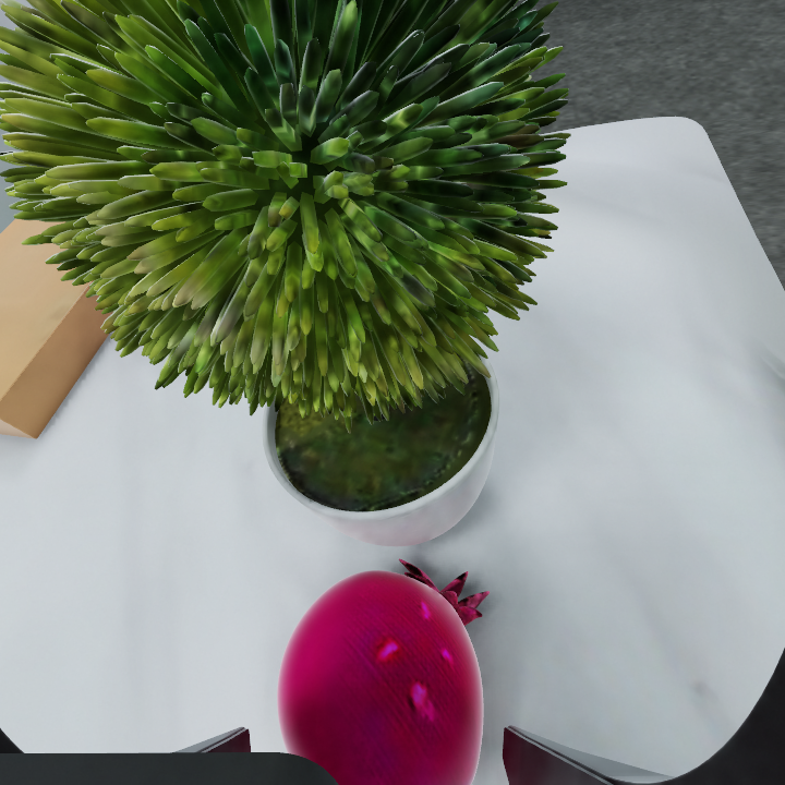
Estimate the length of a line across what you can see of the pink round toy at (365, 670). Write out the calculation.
Real size: about 6.8 cm
Edge pixels: (280, 667), (480, 676)
Apparent size = sqrt((480 - 280)^2 + (676 - 667)^2) = 200 px
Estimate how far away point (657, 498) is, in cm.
21.1
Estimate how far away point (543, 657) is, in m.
0.19
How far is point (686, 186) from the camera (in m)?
0.33
